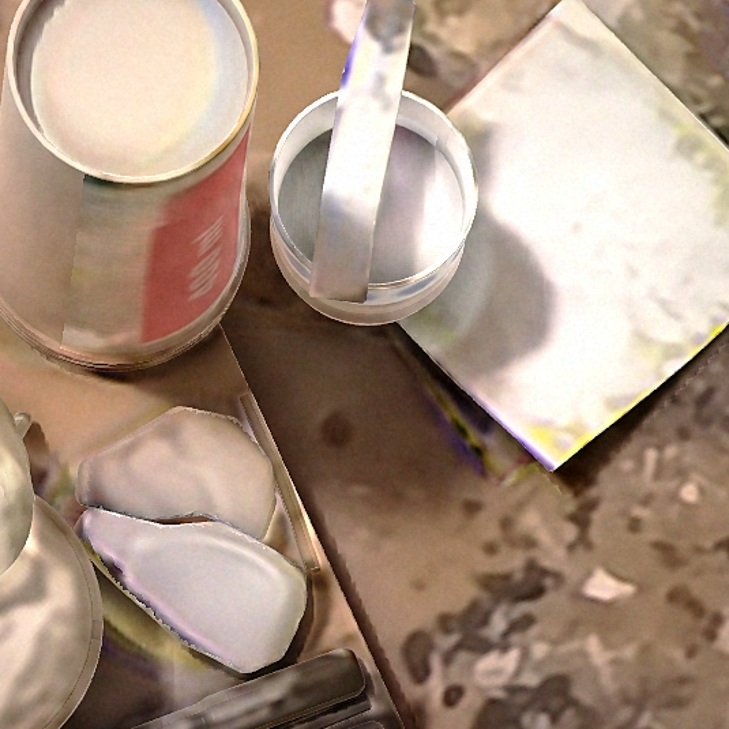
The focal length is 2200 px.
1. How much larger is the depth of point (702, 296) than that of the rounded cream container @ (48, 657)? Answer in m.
About 0.123 metres further away.
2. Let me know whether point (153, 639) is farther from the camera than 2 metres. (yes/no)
No.
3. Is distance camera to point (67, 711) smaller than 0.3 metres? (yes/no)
No.
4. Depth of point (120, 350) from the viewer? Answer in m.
Close to 0.693 metres.
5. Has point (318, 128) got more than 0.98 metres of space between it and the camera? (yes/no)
No.
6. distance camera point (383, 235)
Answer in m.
0.711 metres.
